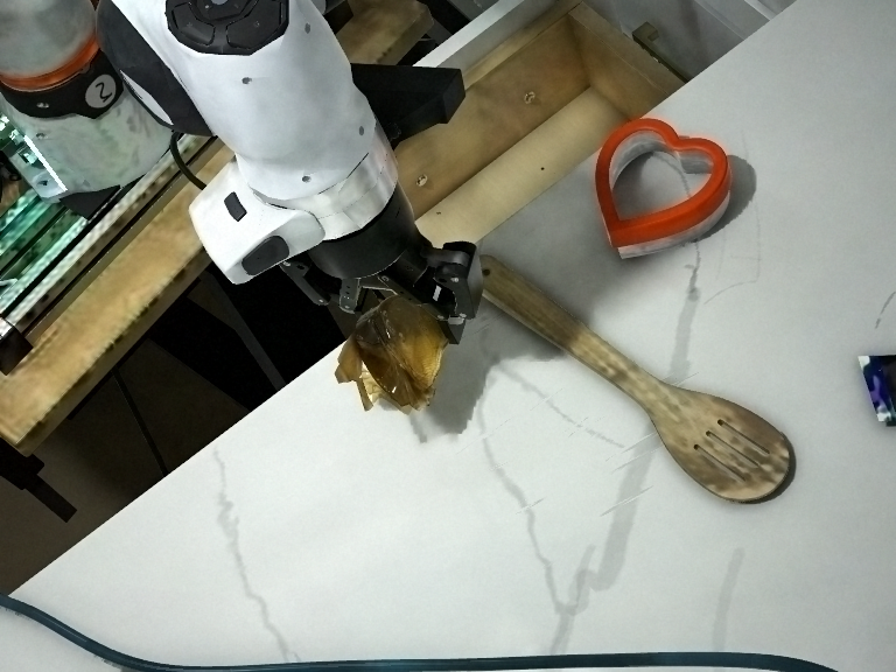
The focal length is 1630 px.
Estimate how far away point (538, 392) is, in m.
1.168
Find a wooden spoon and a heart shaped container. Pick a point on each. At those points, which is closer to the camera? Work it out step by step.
Wooden spoon: pixel (684, 427), depth ≈ 111.5 cm
Heart shaped container: pixel (652, 134), depth ≈ 123.0 cm
Compare the depths: 111.5 < 123.0
Answer: wooden spoon
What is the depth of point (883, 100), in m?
1.219
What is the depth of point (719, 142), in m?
1.239
